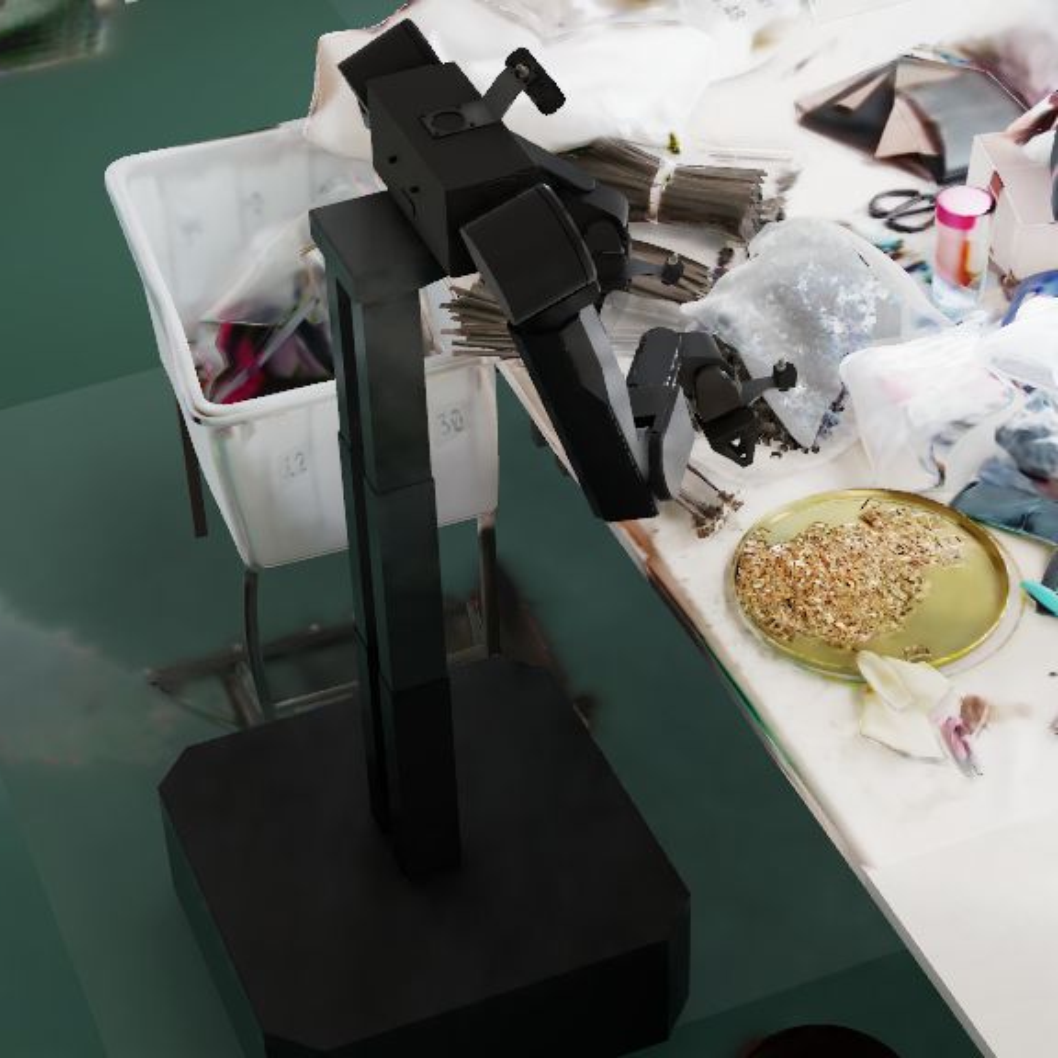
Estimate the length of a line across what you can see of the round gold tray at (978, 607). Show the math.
Actual size ≈ 33.9 cm
Opposite edges: (731, 582), (1009, 582)
Size in pixels = 1009 - 731 = 278 px
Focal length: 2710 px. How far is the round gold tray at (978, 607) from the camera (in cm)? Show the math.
Distance = focal length × actual size / size in pixels = 2710 × 33.9 / 278 = 330.5 cm
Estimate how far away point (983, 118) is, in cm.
409.5
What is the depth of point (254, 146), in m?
4.287
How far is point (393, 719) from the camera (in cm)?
348.3
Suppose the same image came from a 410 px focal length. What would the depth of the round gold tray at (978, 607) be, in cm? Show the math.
Distance = focal length × actual size / size in pixels = 410 × 33.9 / 278 = 50.0 cm
